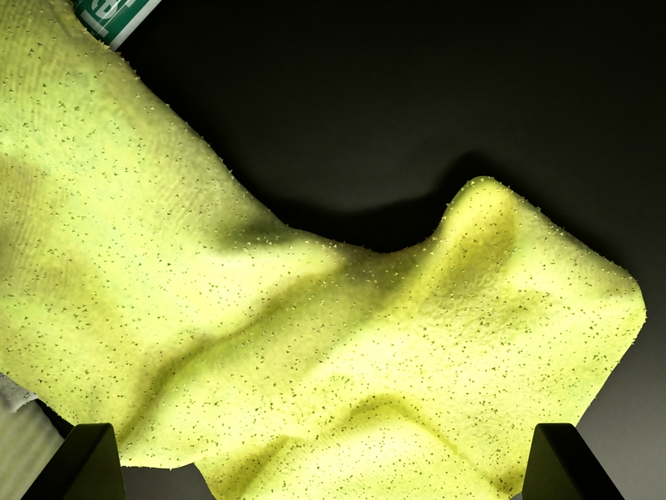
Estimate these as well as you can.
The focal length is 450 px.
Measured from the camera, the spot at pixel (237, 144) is 180 millimetres away.
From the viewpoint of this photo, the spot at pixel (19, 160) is 163 millimetres away.
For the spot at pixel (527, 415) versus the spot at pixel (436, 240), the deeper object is the spot at pixel (527, 415).
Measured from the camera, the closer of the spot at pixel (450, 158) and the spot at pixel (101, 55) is the spot at pixel (101, 55).
